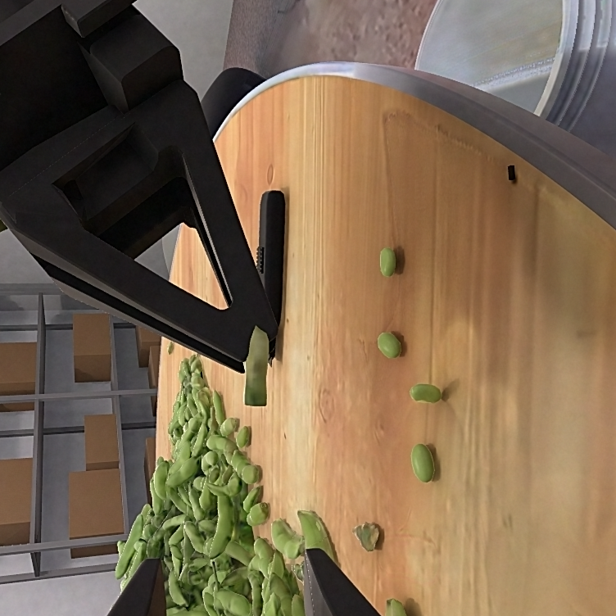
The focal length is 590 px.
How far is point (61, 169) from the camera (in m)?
0.164
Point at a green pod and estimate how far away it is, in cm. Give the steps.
Location: (256, 381)
Opposite edges: (254, 406), (257, 326)
Apparent size = sqrt((257 - 254)^2 + (406 - 326)^2) = 80 px
Actual size: about 2.3 cm
Distance = focal length * actual size / apparent size = 590 * 2.3 / 80 = 17.0 cm
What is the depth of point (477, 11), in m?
0.869
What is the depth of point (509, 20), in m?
0.887
